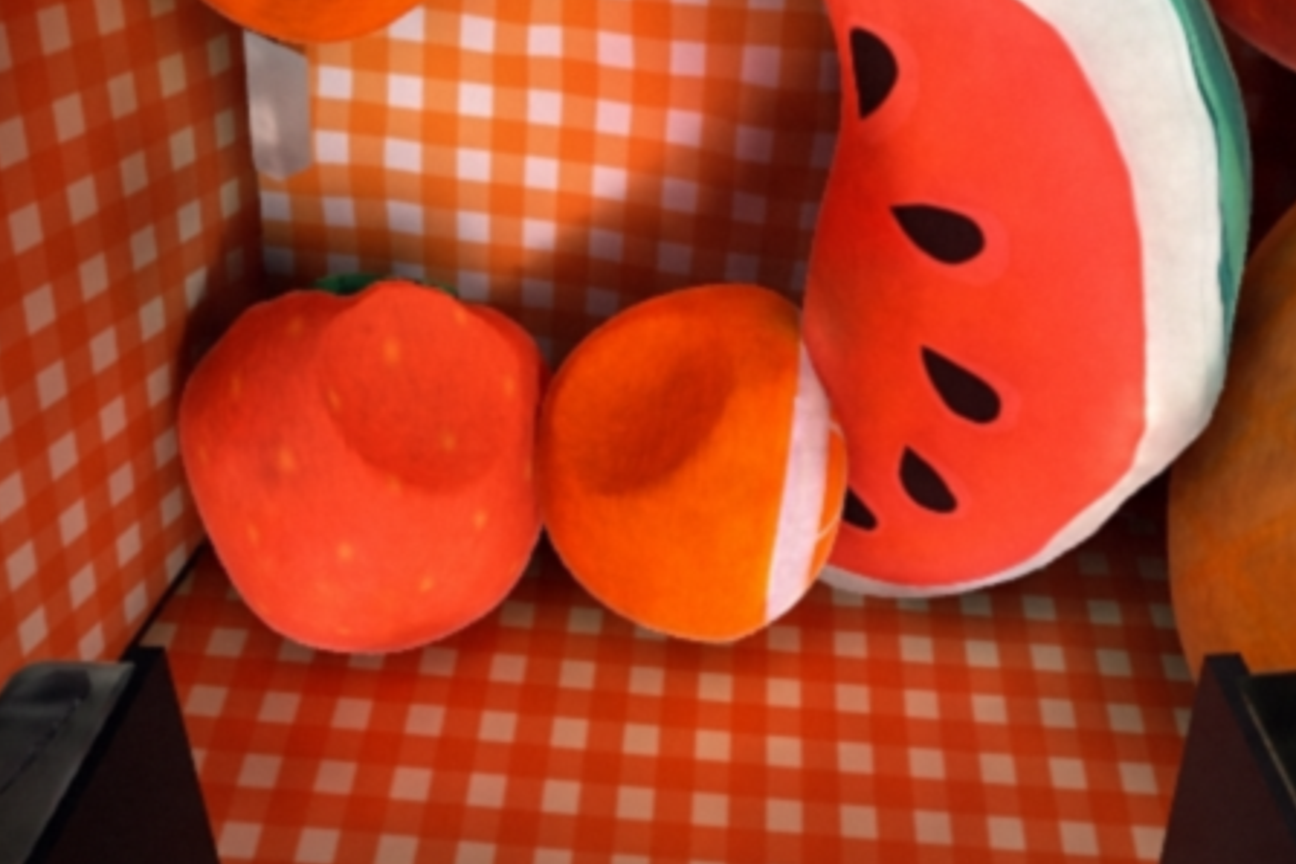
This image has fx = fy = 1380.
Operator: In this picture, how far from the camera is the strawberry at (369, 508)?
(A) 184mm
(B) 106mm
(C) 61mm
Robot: A
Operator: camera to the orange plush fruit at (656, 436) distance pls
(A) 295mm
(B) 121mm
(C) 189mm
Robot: C
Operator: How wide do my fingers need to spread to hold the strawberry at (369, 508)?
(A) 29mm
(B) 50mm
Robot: B
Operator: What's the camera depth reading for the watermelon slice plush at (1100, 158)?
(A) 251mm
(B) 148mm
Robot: B
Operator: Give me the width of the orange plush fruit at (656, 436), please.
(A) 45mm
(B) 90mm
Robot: A
